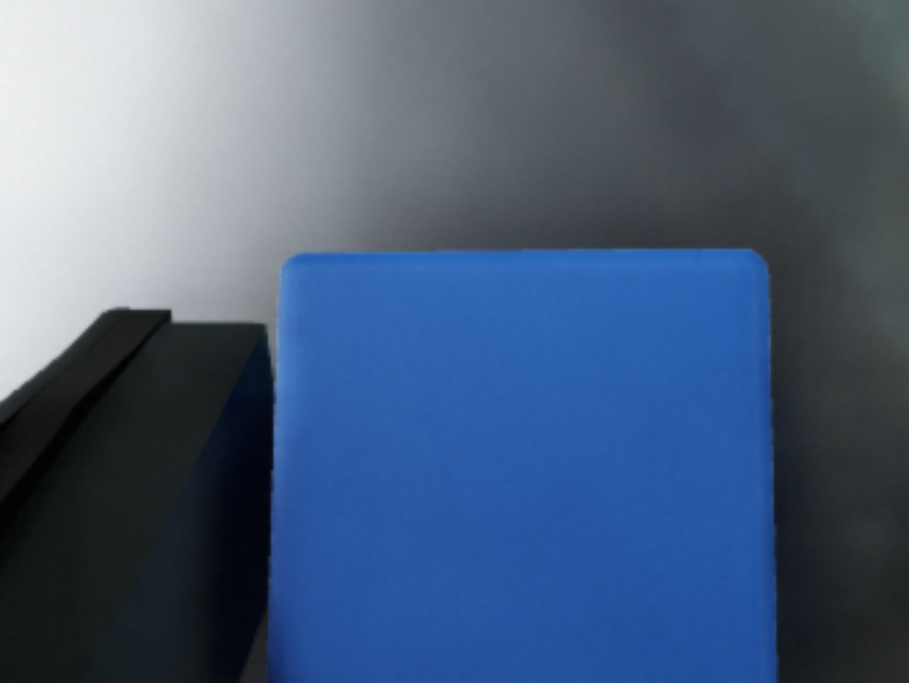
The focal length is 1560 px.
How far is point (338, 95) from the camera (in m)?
0.144
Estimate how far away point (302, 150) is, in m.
0.143
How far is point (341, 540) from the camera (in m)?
0.104
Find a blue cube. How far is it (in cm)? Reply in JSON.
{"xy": [592, 474], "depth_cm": 10.5}
